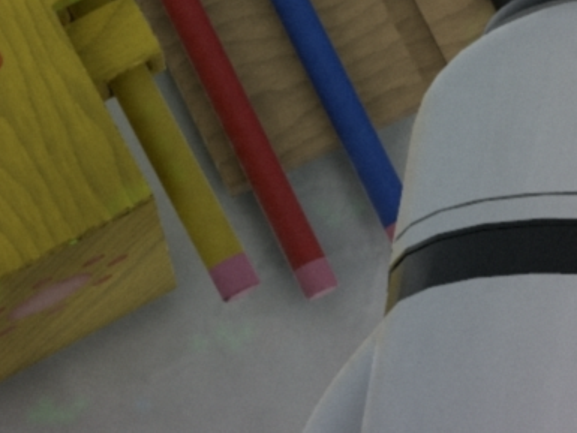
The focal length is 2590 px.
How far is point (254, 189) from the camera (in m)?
0.589
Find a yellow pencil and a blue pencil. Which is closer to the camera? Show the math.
Yellow pencil: pixel (224, 247), depth: about 50.5 cm
Blue pencil: pixel (316, 60), depth: about 59.3 cm
Comparison: 50.5 < 59.3
Closer: yellow pencil
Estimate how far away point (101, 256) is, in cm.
52.6
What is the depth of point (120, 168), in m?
0.500
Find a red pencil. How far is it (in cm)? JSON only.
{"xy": [225, 86], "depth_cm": 59.2}
